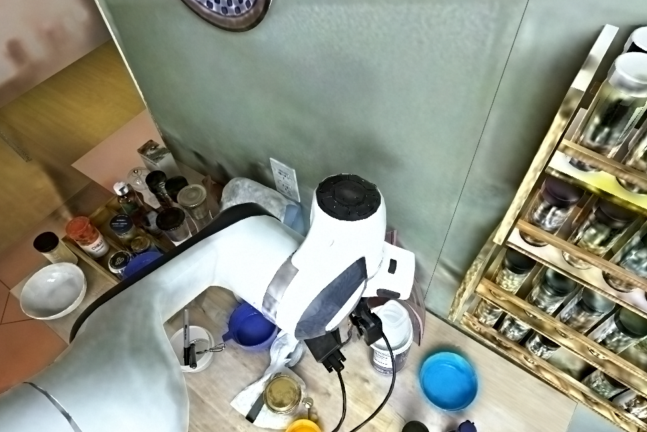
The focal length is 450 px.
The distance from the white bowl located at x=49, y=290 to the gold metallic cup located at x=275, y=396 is 0.632 meters.
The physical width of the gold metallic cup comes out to 0.073 meters.
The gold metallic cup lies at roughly 0.857 meters from the camera.
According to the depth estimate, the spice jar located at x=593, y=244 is 0.480 meters from the camera.
